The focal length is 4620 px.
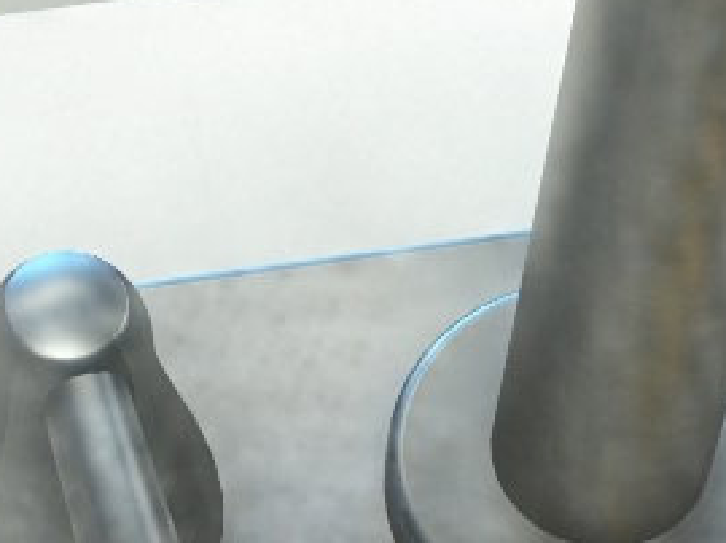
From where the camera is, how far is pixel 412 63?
465 mm

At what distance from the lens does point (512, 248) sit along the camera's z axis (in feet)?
1.431

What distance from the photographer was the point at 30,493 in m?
0.387

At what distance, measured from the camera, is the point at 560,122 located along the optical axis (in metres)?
0.370

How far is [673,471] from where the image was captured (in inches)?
15.91

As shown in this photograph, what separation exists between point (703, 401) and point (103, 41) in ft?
0.310

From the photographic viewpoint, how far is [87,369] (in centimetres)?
37.5

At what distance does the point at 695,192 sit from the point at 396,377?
7.0 cm

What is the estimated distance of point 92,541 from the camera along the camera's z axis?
36.9 cm

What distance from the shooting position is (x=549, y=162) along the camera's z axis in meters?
0.376

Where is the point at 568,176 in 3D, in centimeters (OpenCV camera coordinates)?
(1.7, -0.8, 37.2)

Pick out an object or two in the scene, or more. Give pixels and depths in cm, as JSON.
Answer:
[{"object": "toy tap knob", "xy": [100, 479], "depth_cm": 37.1}]

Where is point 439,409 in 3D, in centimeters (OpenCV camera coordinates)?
(0.7, 1.3, 42.0)
